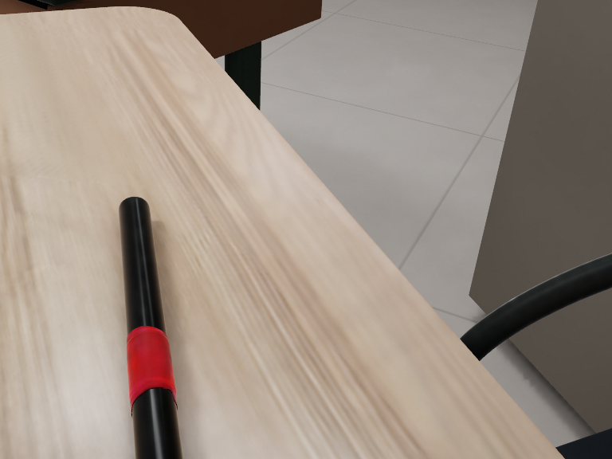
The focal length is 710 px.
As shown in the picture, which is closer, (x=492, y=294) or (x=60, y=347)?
(x=60, y=347)

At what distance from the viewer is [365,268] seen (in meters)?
0.26

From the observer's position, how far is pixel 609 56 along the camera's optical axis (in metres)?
0.92

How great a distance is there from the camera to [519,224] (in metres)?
1.15

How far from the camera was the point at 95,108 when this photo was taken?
352 mm

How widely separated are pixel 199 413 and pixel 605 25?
0.89 m

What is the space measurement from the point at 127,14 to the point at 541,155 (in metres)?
0.77

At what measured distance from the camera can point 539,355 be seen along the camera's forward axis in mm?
1166

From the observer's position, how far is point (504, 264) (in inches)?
47.71

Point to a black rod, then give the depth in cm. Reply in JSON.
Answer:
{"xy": [159, 403], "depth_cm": 18.3}

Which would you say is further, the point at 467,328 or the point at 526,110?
the point at 467,328

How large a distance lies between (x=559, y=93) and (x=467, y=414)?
0.91 metres

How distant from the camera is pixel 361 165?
182.9cm

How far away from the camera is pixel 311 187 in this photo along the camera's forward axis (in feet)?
0.99

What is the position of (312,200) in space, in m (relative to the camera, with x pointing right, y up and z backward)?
(0.003, 0.012, -0.292)

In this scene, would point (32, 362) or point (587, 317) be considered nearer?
point (32, 362)

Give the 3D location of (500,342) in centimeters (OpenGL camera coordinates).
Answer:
(6.4, -3.7, -23.4)

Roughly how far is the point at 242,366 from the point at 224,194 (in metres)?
0.10
